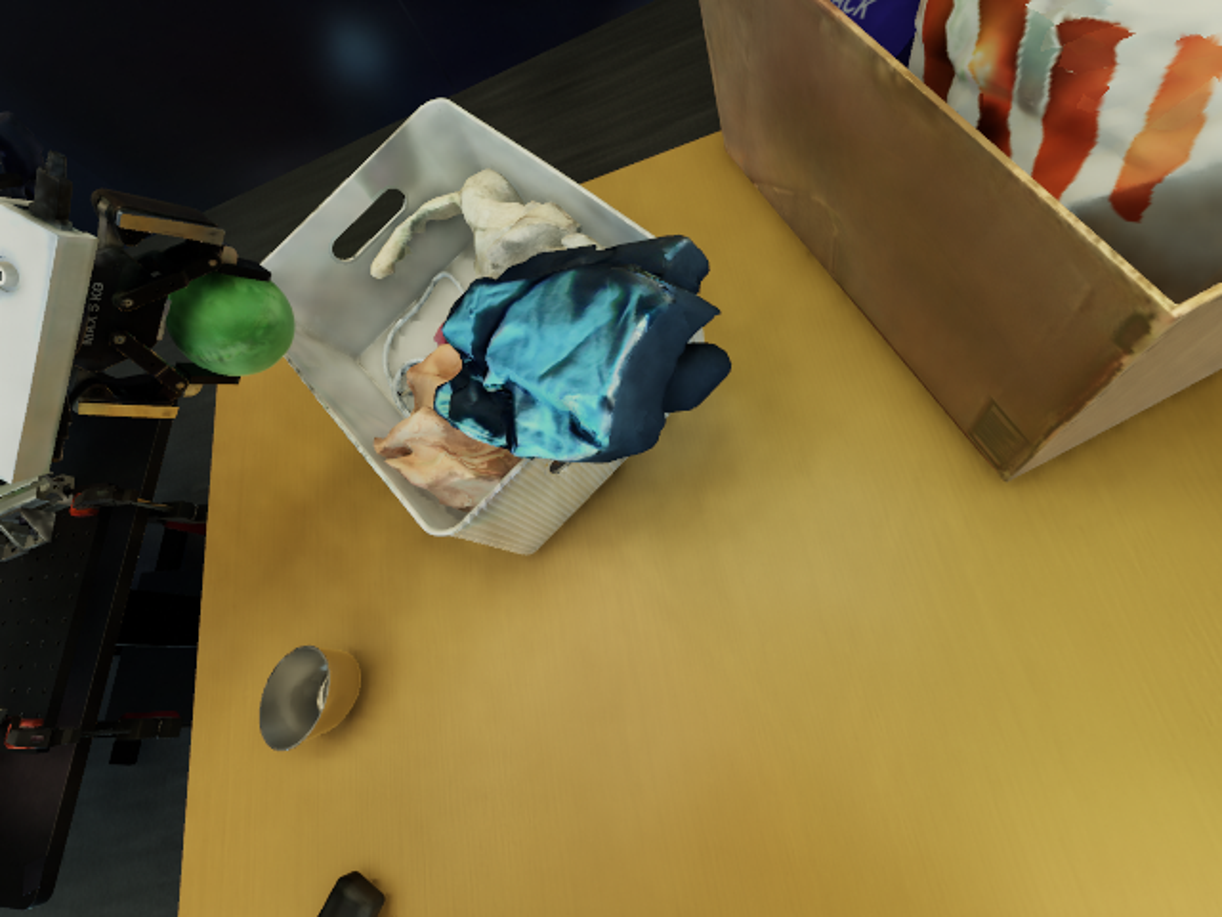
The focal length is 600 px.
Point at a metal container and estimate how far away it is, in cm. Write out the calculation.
Position in the image: (323, 679)
Endpoints: (286, 653), (325, 731)
Apparent size = √((325 − 286)² + (731 − 653)²) = 87 px
Real size ≈ 8.2 cm
Depth = focal length × real size ÷ apparent size = 600 × 8.2 ÷ 87 = 56.6 cm
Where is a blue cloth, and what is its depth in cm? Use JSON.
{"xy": [568, 367], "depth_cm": 40.0}
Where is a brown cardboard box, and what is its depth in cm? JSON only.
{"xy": [831, 128], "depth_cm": 44.1}
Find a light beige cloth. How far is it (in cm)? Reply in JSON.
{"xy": [508, 245], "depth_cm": 56.6}
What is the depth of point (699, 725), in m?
0.51
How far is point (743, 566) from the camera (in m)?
0.54
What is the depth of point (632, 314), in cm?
38.7
